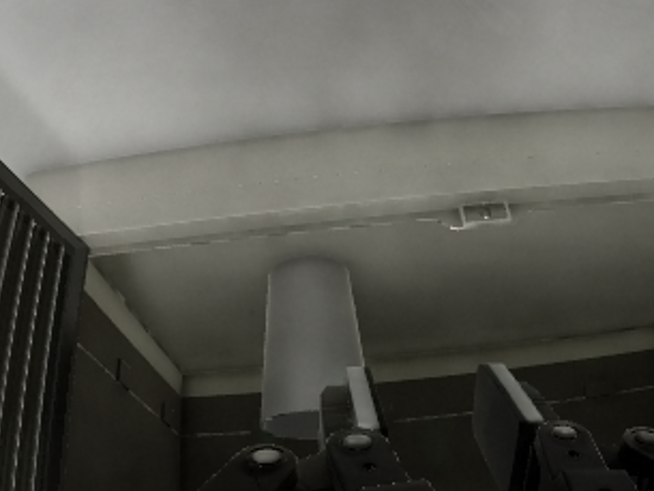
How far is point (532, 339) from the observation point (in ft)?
1.743

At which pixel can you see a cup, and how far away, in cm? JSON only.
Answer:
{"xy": [299, 350], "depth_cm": 34.7}

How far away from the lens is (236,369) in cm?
54.2

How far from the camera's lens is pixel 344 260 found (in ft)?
1.295

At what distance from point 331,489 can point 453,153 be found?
20.4 centimetres

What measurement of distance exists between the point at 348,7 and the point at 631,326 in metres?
0.430

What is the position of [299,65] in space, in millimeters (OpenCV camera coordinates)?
(-11, -78, 264)

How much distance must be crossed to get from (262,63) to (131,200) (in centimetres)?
9.1

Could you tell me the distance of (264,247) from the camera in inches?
14.79

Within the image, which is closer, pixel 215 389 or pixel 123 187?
pixel 123 187

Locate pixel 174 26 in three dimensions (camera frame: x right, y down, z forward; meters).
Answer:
(-0.061, -0.090, 0.239)

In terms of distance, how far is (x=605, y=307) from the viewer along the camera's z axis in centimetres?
48.5

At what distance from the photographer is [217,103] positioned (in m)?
0.279

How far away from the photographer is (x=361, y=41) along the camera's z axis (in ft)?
0.835

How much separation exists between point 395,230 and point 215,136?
127 millimetres

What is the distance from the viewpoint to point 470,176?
0.913ft
